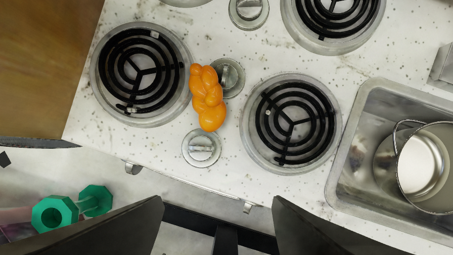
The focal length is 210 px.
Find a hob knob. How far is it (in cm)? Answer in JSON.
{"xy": [251, 8], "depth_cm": 25.7}
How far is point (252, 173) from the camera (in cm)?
27.6
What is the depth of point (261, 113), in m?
0.266
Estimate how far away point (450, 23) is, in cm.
27.1
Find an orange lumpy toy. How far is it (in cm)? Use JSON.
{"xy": [208, 84], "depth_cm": 23.9}
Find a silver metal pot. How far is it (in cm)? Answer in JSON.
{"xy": [428, 173], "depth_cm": 34.2}
